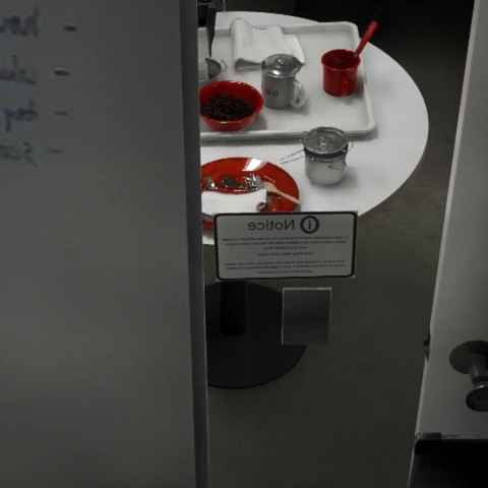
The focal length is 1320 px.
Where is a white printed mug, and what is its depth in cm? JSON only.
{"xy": [282, 100], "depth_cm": 307.1}
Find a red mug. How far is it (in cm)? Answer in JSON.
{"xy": [340, 73], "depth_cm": 306.6}
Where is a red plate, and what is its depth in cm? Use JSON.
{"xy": [272, 175], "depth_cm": 289.5}
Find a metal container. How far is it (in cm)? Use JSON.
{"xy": [329, 172], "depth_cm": 286.1}
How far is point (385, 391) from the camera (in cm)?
340.4
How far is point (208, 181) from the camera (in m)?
2.900
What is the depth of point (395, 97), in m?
3.116
